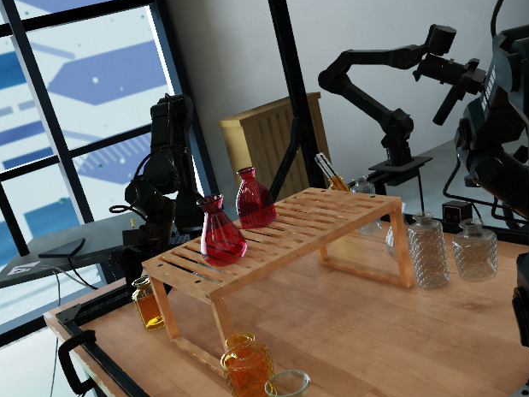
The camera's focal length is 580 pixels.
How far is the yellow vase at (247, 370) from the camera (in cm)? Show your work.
Physical span ≈ 7.1 cm
Opposite edges: (225, 378), (273, 363)
Apparent span = √((273 - 225)² + (378 - 363)²) = 50 px
Distance = focal length × physical span / apparent span = 580 × 7.1 / 50 = 82.4 cm
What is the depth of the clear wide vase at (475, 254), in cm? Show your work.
Physical span ≈ 11.0 cm
Opposite edges: (475, 218), (475, 282)
Apparent span = 282 - 218 = 64 px
Distance = focal length × physical span / apparent span = 580 × 11.0 / 64 = 99.7 cm
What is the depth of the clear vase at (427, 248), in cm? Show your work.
Physical span ≈ 13.8 cm
Opposite edges: (422, 211), (434, 289)
Apparent span = √((434 - 422)² + (289 - 211)²) = 79 px
Distance = focal length × physical span / apparent span = 580 × 13.8 / 79 = 101.3 cm
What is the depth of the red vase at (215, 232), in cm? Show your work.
Physical span ≈ 11.2 cm
Opposite edges: (199, 199), (231, 264)
Apparent span = √((231 - 199)² + (264 - 199)²) = 72 px
Distance = focal length × physical span / apparent span = 580 × 11.2 / 72 = 90.2 cm
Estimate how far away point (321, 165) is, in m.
1.514
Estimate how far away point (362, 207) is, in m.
1.018
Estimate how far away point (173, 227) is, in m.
2.324
